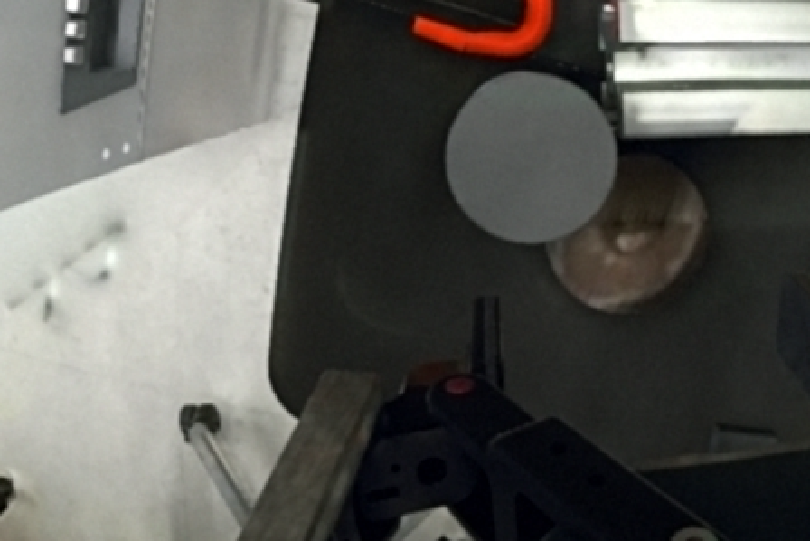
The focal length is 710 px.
> Planning a pinch grasp: is the grey cylinder @ <550, 152> narrower than the 10 cm finger gap? (Y/N)
Y
> Range to the grey cylinder @ <550, 152>? Reply in plain English.
Looks like 18.0 cm.
